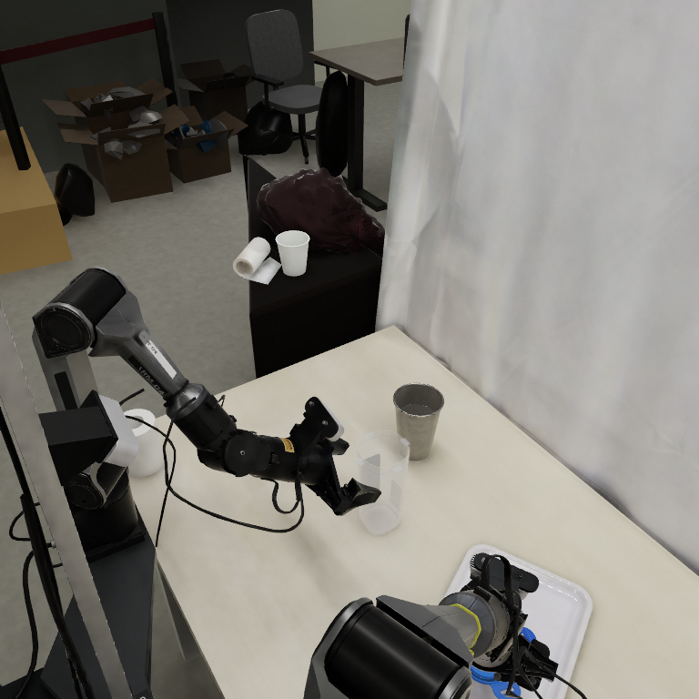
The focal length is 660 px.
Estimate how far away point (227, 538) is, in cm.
106.9
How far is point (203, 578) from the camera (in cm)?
101.1
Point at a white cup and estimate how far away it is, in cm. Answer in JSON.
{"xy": [296, 265], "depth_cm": 148.3}
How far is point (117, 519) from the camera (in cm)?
96.2
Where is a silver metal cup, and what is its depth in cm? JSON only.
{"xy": [419, 409], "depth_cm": 119.6}
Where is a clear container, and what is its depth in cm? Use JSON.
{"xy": [383, 446], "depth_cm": 104.7}
